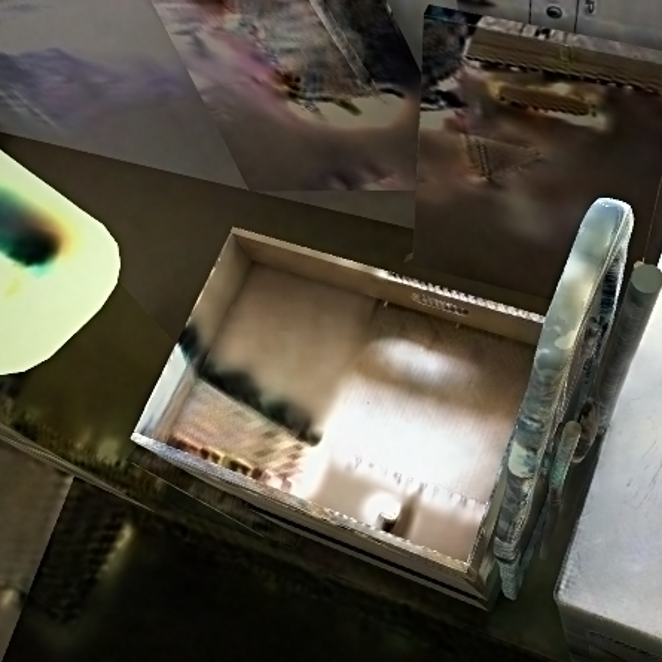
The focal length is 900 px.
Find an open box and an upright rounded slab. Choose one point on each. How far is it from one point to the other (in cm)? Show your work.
Open box: pixel (435, 408), depth ≈ 126.2 cm
Upright rounded slab: pixel (582, 307), depth ≈ 72.9 cm
Offset in the image plane ≈ 13.9 cm
Depth offset = 126.2 − 72.9 = 53.3 cm
Distance = √(offset in the image plane² + depth offset²) = √(13.9² + 53.3²) = 55.1 cm
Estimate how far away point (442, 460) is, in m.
1.234
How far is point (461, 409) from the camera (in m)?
1.252
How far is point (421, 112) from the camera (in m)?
1.747
